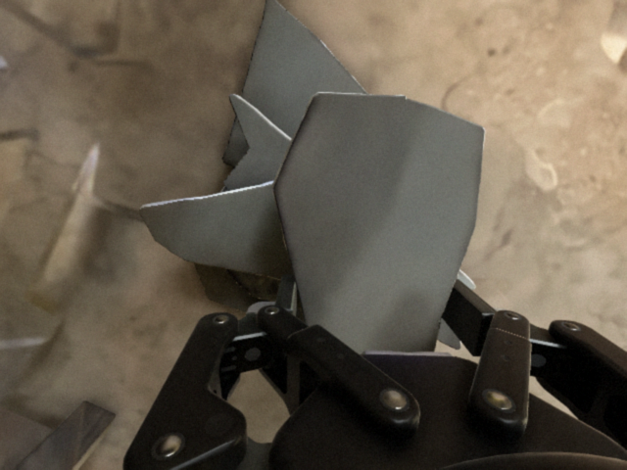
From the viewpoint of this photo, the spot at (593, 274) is 11.1 in away.
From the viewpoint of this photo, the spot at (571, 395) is 4.1 in away.
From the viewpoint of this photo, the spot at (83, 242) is 10.4 in away.
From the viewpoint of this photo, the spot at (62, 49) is 8.9 in away.
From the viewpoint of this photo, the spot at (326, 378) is 3.1 in away.
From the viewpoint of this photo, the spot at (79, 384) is 11.9 in away.
